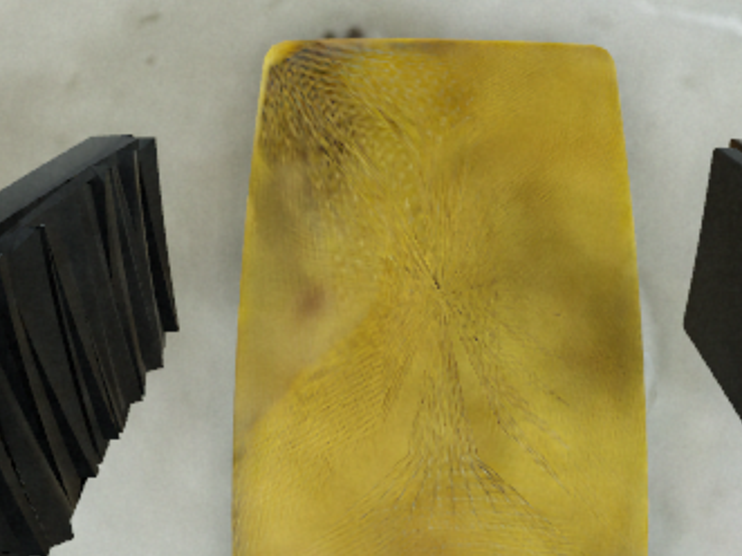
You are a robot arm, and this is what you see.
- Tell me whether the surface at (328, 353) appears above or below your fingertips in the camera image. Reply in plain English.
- In the camera image, the surface at (328, 353) is below the fingertips.
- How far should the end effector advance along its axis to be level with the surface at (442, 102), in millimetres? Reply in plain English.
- The fingertips would come level with the surface at (442, 102) after a forward move of 47 millimetres.
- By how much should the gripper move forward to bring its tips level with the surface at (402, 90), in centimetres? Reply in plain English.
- Only counting the approach direction, the surface at (402, 90) is forward of the fingertip plane by 4.9 centimetres.
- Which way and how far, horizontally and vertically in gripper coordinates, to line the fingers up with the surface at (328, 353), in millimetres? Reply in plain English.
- To center the surface at (328, 353) on the tool axis, the gripper moves 18 millimetres left and 28 millimetres down.
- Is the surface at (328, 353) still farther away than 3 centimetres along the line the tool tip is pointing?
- no
